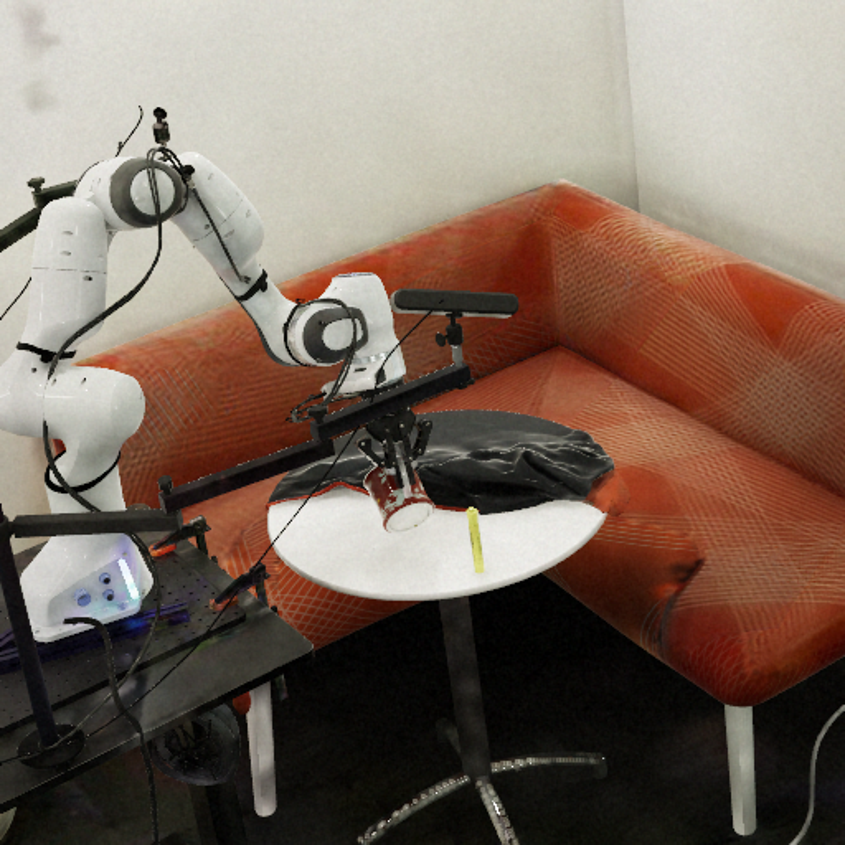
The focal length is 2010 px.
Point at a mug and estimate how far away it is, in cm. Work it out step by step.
Location: (416, 507)
Edge pixels: (375, 506), (420, 481)
Apparent span = √((420 − 375)² + (506 − 481)²) = 51 px
Actual span ≈ 8.6 cm
Depth = focal length × actual span / apparent span = 2010 × 8.6 / 51 = 338.9 cm
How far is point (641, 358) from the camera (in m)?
4.273
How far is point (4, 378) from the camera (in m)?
2.961
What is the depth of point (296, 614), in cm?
378.2
